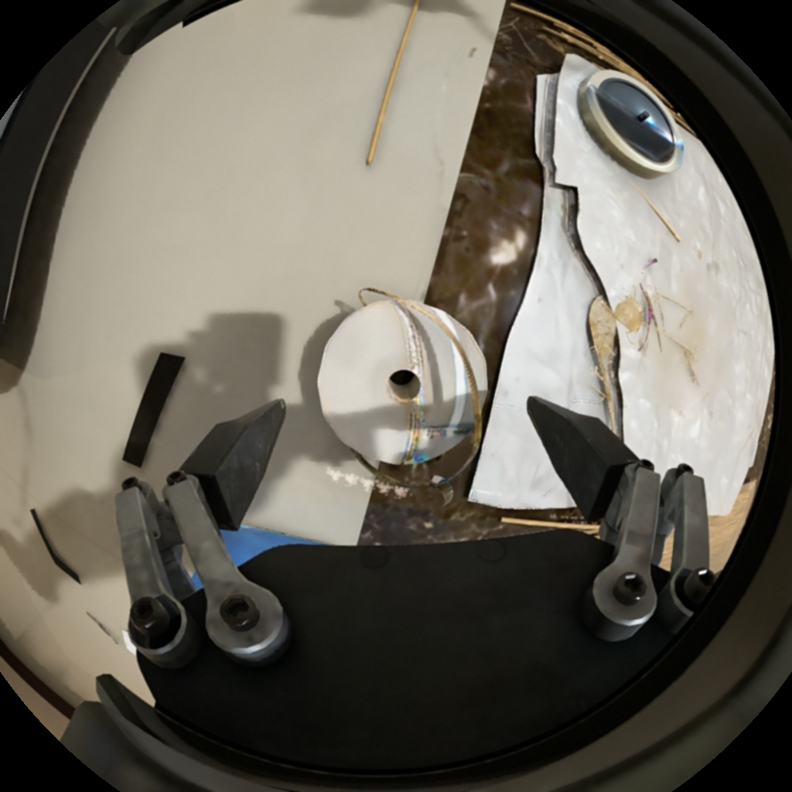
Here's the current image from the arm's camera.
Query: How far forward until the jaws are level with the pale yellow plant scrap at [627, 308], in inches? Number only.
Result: 2.0
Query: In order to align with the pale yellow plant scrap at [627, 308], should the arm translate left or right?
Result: right
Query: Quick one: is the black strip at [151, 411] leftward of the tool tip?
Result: yes
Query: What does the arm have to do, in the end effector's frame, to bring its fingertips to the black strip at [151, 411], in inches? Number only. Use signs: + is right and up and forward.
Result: -7.0, -1.3, 1.7
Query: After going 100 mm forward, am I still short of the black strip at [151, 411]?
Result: no
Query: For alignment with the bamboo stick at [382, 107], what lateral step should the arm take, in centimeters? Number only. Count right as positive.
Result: -1.2
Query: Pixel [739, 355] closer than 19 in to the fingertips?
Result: yes
